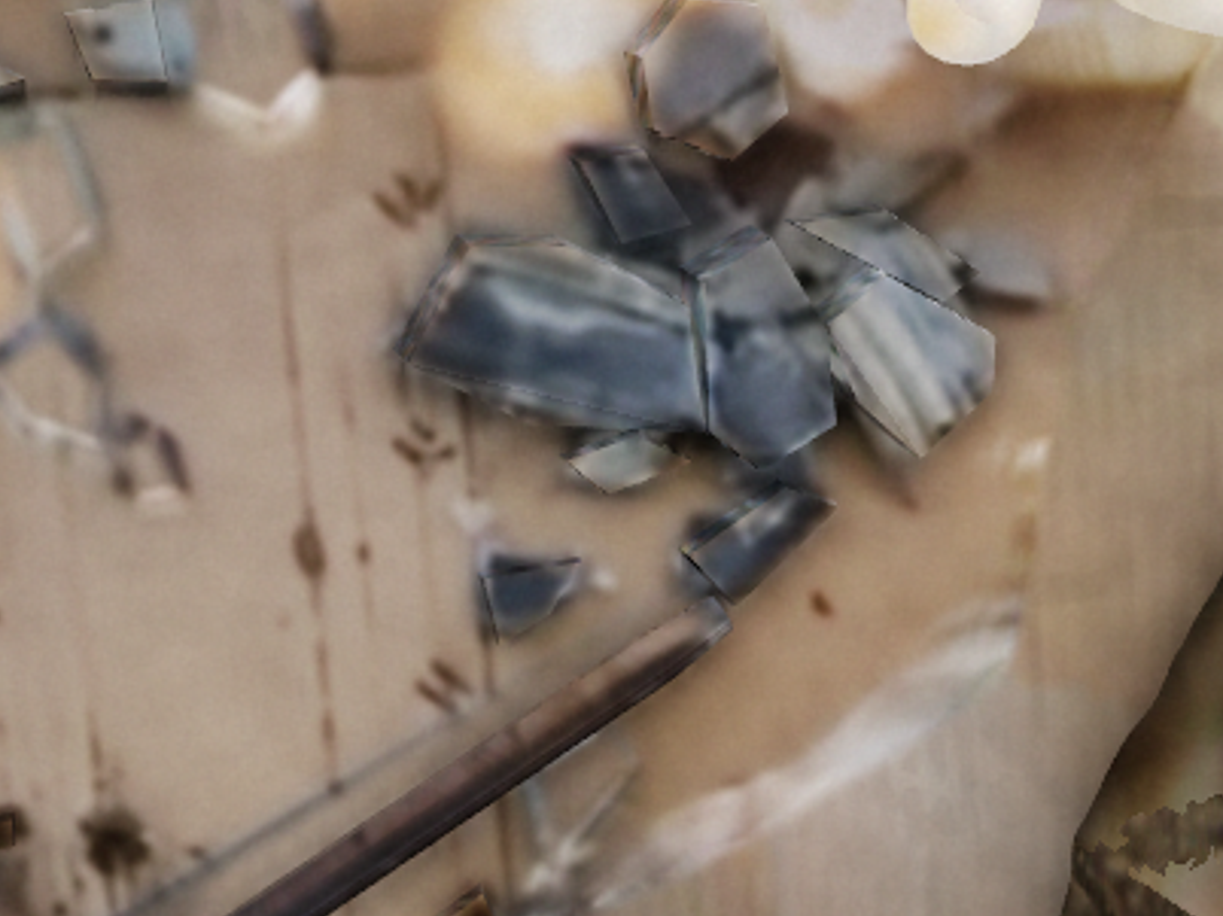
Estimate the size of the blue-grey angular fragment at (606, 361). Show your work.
Real size ≈ 8.5 cm
Edges: (432, 274), (702, 409)
Size in the image = √((702 − 432)² + (409 − 274)²) = 302 px
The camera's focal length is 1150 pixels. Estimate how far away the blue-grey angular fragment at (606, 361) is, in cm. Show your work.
Distance from the camera = focal length × real size ÷ size in the image = 1150 × 8.5 ÷ 302 = 32.4 cm
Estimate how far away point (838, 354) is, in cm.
32.6
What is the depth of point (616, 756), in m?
0.34
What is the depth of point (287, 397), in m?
0.33
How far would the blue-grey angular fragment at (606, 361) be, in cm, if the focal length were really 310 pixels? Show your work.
Distance from the camera = focal length × real size ÷ size in the image = 310 × 8.5 ÷ 302 = 8.7 cm
